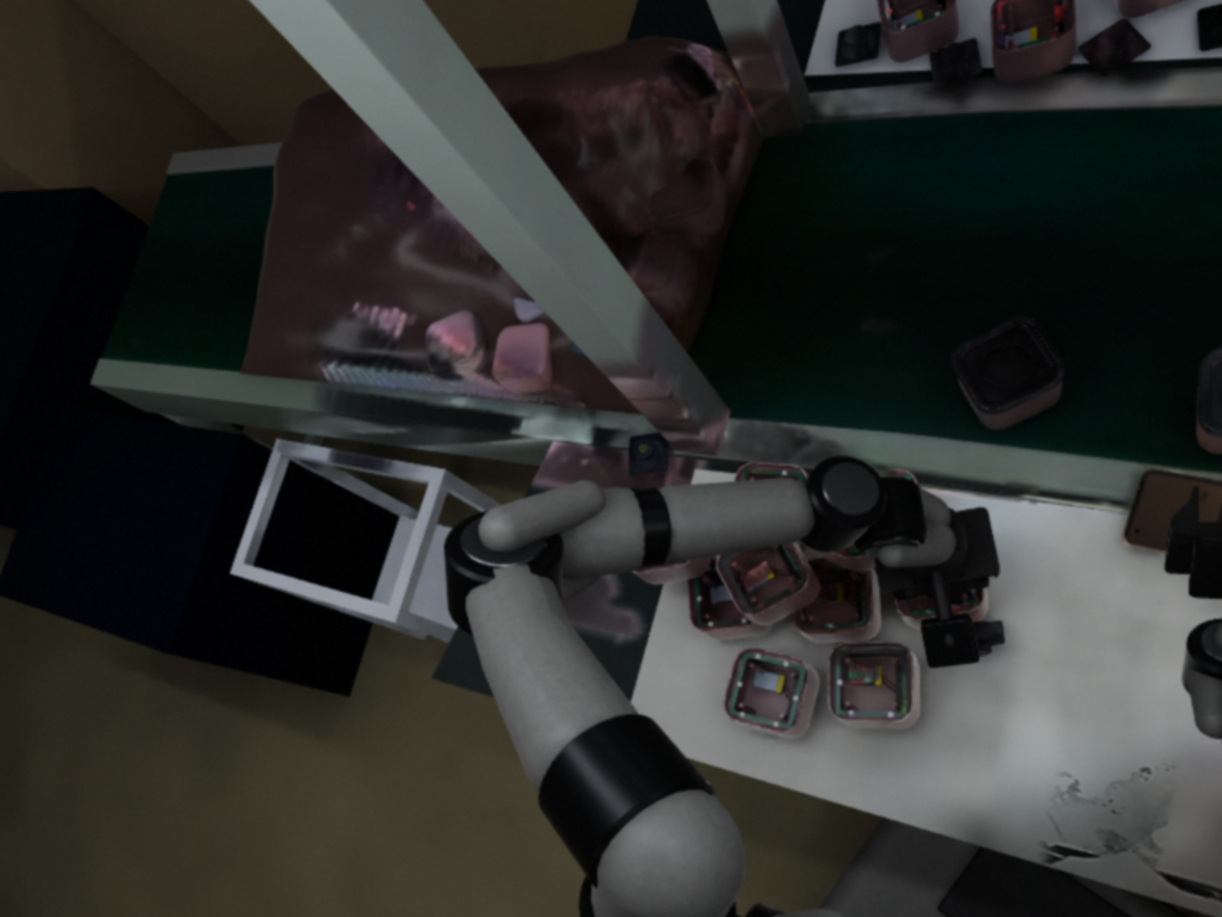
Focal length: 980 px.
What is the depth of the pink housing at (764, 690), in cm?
101.3
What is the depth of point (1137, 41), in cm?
108.6
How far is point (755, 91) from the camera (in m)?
1.216
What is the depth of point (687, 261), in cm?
124.5
